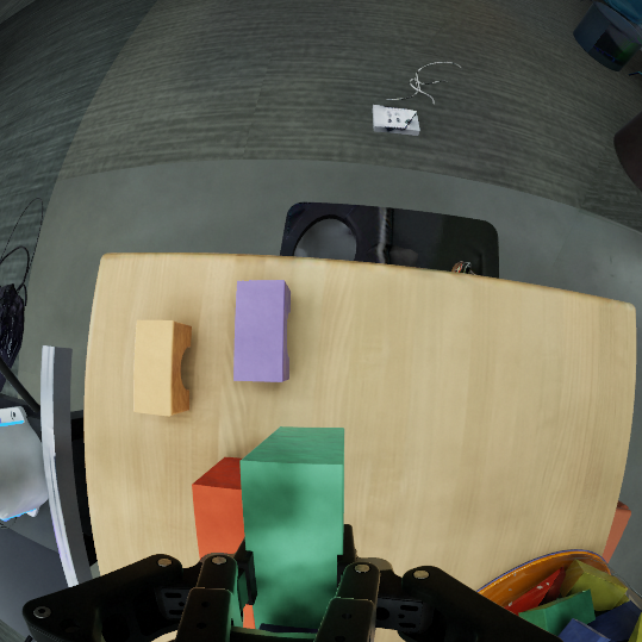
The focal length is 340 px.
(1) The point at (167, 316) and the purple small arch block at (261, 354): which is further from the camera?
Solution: point at (167, 316)
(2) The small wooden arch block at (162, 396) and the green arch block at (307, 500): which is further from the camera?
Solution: small wooden arch block
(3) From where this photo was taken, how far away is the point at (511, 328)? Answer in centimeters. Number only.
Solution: 27.5
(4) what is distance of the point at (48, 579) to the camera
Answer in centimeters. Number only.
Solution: 34.7
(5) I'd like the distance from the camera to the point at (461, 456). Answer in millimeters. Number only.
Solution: 261
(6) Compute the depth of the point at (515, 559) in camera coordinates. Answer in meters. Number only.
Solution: 0.243
